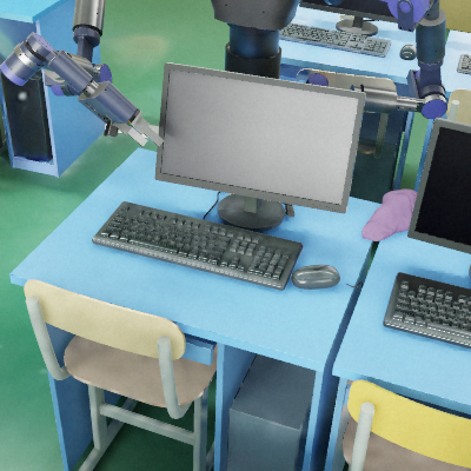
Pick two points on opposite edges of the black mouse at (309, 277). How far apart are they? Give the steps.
True size ≈ 10.7 cm
Opposite edges: (290, 277), (340, 277)
Apparent size = 340 - 290 = 50 px
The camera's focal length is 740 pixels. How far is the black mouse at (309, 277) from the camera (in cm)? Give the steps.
Depth = focal length · true size / apparent size = 740 · 10.7 / 50 = 158.4 cm
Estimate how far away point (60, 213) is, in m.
3.057
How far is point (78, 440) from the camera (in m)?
2.062
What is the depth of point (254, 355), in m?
1.898
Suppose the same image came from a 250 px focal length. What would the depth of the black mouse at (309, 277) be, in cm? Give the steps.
Depth = focal length · true size / apparent size = 250 · 10.7 / 50 = 53.5 cm
